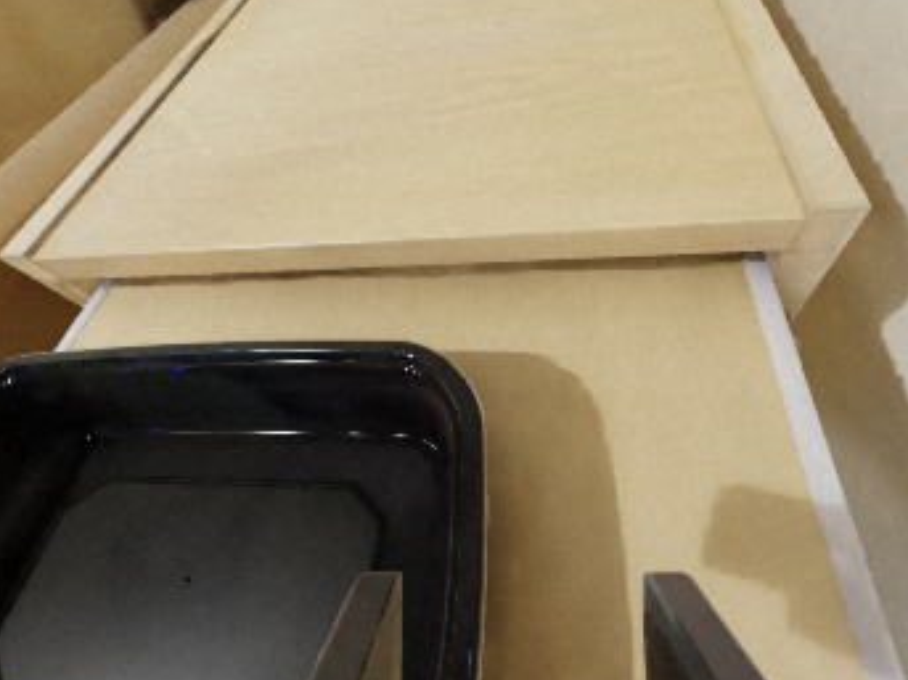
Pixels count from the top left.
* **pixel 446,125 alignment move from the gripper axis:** 3cm left, 15cm up.
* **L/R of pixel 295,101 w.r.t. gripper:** Left.
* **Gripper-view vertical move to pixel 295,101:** Up.
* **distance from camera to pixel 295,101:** 27cm.
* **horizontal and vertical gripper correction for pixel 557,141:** 3cm right, 13cm up.
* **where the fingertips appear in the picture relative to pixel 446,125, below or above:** Below.
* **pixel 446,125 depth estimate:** 23cm.
